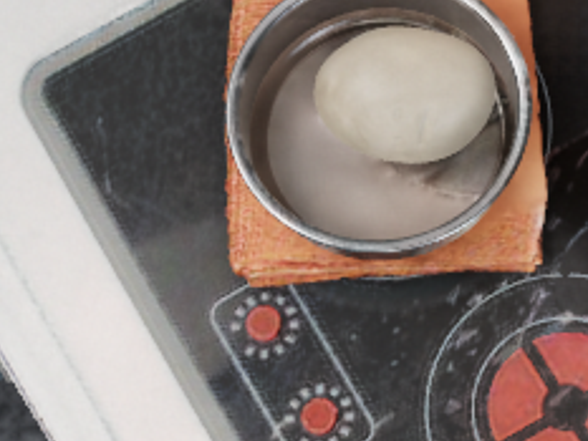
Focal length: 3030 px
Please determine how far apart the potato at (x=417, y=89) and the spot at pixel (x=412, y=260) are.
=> approx 5.9 cm
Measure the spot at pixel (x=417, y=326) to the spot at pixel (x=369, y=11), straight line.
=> About 11.0 cm apart.
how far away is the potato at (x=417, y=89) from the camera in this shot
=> It's 97.4 cm away.
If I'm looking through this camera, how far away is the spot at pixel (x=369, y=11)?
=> I'd estimate 102.1 cm.
